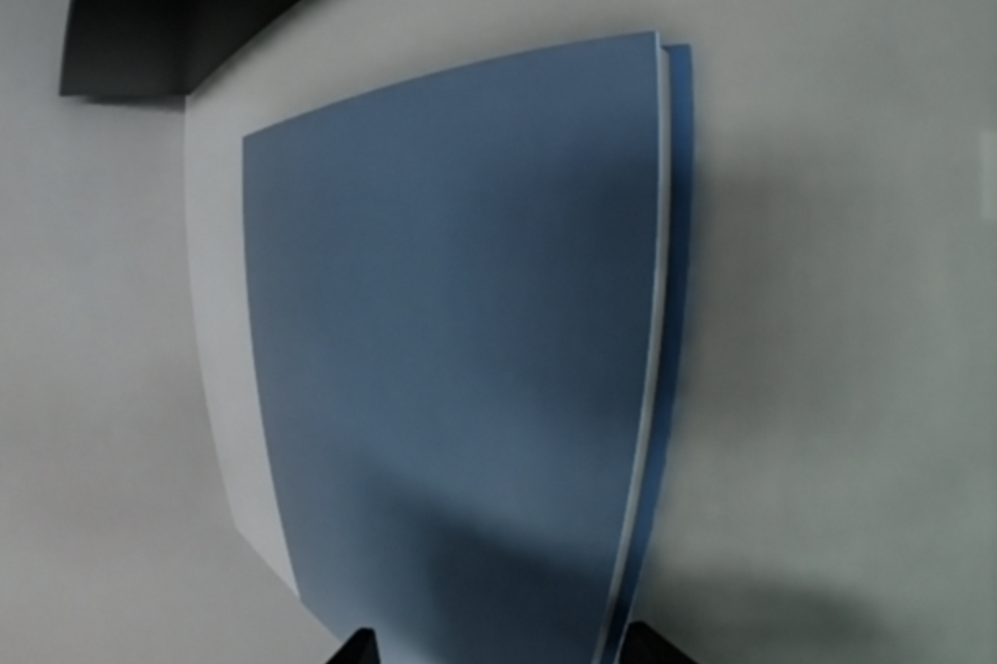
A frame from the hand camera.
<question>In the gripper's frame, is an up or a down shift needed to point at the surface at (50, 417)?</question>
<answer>You'd move down.</answer>
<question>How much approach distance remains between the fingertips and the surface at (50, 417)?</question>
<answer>11 cm more.</answer>
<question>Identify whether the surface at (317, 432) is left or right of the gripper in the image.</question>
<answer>For the surface at (317, 432), it's left.</answer>
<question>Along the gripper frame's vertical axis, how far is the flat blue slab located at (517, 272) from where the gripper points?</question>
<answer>Go 8 cm up.</answer>
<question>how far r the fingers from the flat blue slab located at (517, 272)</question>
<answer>8 cm.</answer>
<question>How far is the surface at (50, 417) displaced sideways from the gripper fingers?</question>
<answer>About 24 cm left, I think.</answer>
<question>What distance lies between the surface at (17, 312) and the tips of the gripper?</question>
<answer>About 27 cm.</answer>
